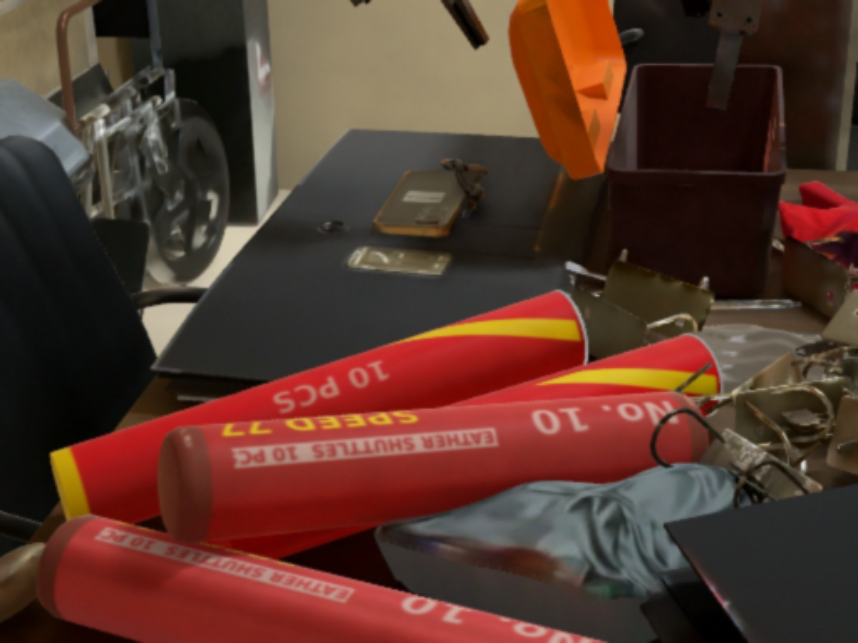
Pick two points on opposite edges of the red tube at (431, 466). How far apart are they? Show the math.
True size ≈ 7.2 cm
Edges: (425, 408), (436, 513)
Size in the image = √((436 − 425)² + (513 − 408)²) = 106 px
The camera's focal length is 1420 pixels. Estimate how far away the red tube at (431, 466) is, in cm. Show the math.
Distance = focal length × true size ÷ size in the image = 1420 × 7.2 ÷ 106 = 96.5 cm
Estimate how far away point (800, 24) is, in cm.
167.9
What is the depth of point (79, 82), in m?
3.04
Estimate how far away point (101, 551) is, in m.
0.92
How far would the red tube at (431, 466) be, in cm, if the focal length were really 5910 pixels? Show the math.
Distance = focal length × true size ÷ size in the image = 5910 × 7.2 ÷ 106 = 401.4 cm
